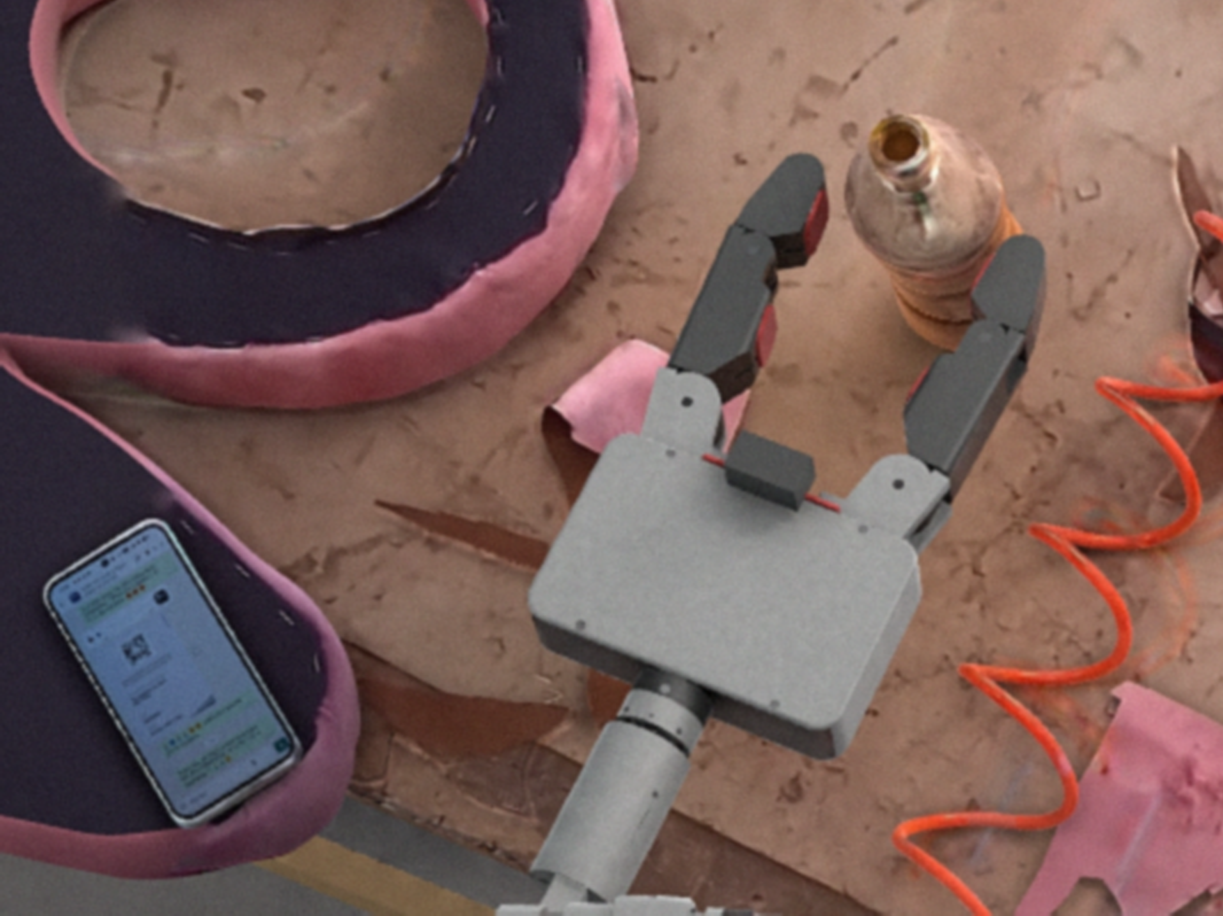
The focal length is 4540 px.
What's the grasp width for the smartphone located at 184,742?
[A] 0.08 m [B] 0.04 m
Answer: A
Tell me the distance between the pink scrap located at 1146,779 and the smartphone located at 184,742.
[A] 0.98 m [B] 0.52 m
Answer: B
